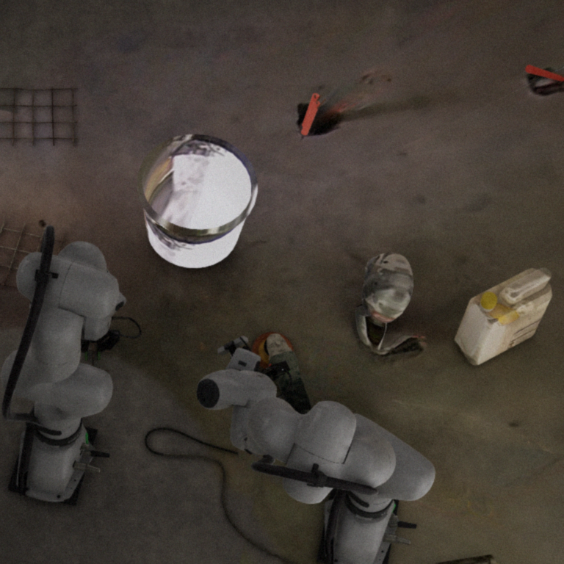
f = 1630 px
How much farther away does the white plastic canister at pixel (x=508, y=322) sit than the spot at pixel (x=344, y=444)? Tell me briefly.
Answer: The gap is 73 cm.
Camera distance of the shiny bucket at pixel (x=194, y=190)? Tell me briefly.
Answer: I'd say 448 cm.
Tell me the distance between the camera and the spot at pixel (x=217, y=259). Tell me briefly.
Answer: Somewhere near 436 cm.
